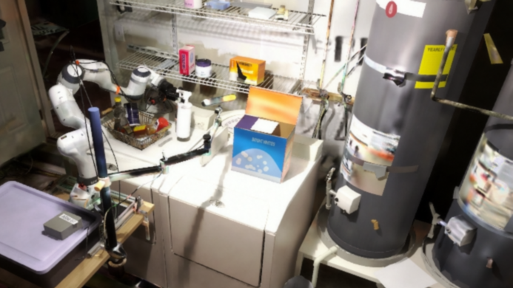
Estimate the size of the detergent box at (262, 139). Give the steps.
True size ~ 45.9 cm
Edges: (255, 177), (273, 90)
Size in the image = sqrt((273 - 255)**2 + (177 - 90)**2) = 89 px
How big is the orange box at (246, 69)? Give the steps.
True size ~ 20.1 cm
Edges: (229, 67), (264, 73)
Size in the image = sqrt((264 - 229)**2 + (73 - 67)**2) = 36 px
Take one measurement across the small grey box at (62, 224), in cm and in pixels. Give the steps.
True size ~ 11.2 cm
Edges: (56, 215), (70, 235)
Size in the image = sqrt((70 - 56)**2 + (235 - 215)**2) = 24 px
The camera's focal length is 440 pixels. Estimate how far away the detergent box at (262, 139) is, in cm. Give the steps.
Depth = focal length * true size / size in the image = 440 * 45.9 / 89 = 226.9 cm
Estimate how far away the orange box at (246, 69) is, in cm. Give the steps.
Depth = focal length * true size / size in the image = 440 * 20.1 / 36 = 245.7 cm
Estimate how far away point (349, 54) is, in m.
2.470
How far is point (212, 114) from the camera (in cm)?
270.2
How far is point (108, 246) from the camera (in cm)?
203.1
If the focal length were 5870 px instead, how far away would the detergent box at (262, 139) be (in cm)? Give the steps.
Depth = focal length * true size / size in the image = 5870 * 45.9 / 89 = 3027.3 cm
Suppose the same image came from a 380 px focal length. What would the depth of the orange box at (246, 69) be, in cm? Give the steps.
Depth = focal length * true size / size in the image = 380 * 20.1 / 36 = 212.2 cm
